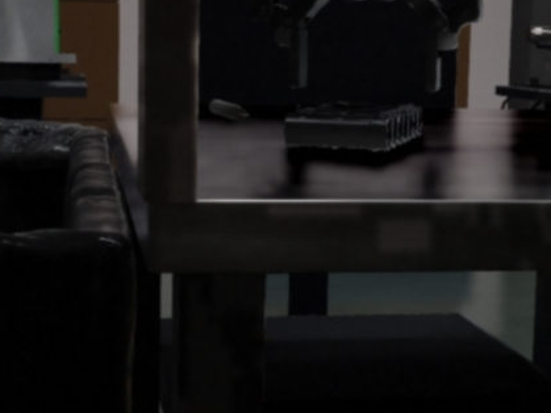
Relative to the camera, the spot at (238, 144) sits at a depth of eighty centimetres.
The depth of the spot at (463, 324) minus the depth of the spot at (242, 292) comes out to one hundred four centimetres.
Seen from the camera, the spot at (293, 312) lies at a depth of one hundred sixty-four centimetres.
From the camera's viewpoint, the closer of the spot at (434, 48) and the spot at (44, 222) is the spot at (434, 48).
